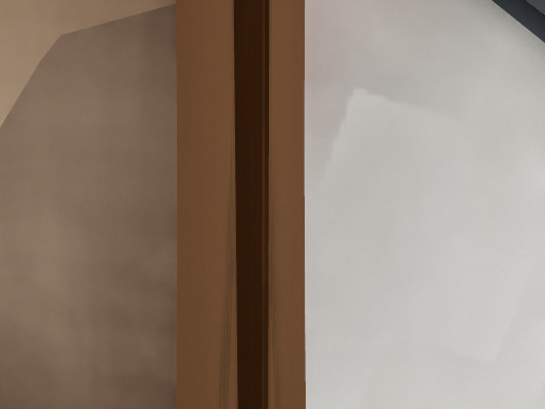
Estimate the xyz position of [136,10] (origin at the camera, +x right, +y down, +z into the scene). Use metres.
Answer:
(-0.008, -0.011, 0.067)

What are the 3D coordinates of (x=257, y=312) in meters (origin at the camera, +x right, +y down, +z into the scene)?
(-0.001, 0.007, 0.073)

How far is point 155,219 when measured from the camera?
0.221m

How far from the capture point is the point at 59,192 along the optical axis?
0.218 meters

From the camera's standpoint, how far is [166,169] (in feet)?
0.710

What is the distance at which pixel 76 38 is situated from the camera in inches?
8.09

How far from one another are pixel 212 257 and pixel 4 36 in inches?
1.59

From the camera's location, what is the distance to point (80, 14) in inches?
2.66

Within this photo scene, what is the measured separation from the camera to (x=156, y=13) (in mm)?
204

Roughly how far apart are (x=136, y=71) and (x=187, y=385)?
191 mm

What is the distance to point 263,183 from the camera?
69 mm

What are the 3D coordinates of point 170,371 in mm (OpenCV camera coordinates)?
(-21, 34, 235)

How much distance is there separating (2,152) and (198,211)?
19.6 cm

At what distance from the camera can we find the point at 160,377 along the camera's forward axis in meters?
0.236

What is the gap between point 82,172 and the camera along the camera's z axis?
0.710 ft
